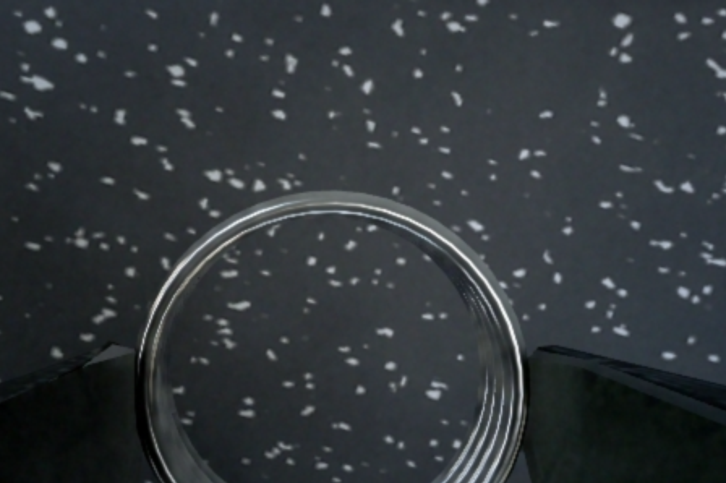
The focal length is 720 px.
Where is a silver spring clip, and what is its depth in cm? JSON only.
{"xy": [499, 402], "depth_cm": 10.8}
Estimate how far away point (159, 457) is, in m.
0.106
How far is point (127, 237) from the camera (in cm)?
25.8
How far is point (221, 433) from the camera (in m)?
0.267
